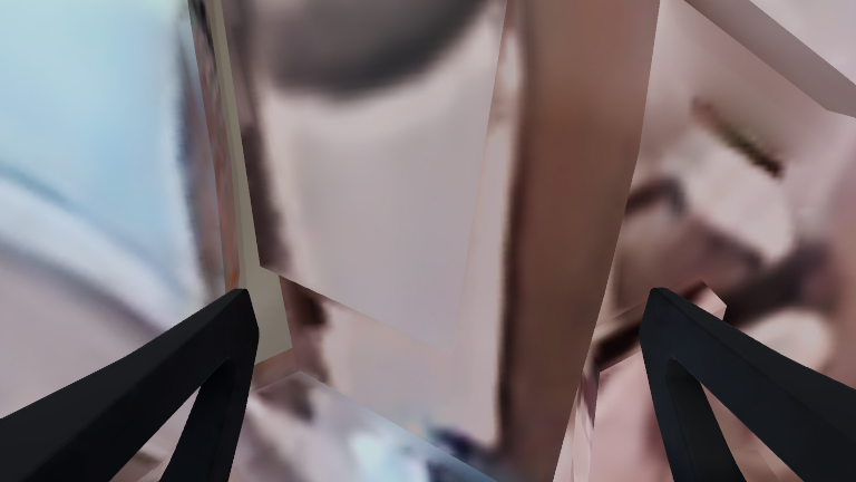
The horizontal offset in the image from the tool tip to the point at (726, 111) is 0.060 metres to the right.
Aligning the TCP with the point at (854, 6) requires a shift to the right.
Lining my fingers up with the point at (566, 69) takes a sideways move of 0.022 metres to the right.
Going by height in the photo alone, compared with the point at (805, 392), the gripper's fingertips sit higher.
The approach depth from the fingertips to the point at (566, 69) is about 0.015 metres.
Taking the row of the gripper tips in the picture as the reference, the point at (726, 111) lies above it.
